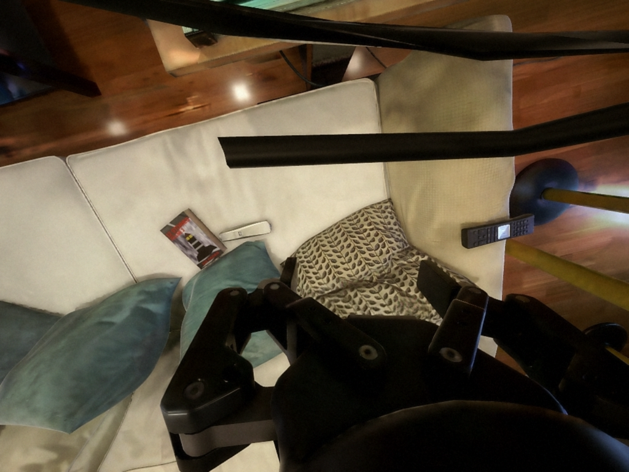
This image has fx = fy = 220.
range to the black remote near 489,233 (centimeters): 50.8
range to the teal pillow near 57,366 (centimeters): 55.2
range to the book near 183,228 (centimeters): 67.0
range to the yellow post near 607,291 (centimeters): 57.8
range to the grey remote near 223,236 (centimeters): 69.4
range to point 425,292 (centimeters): 14.4
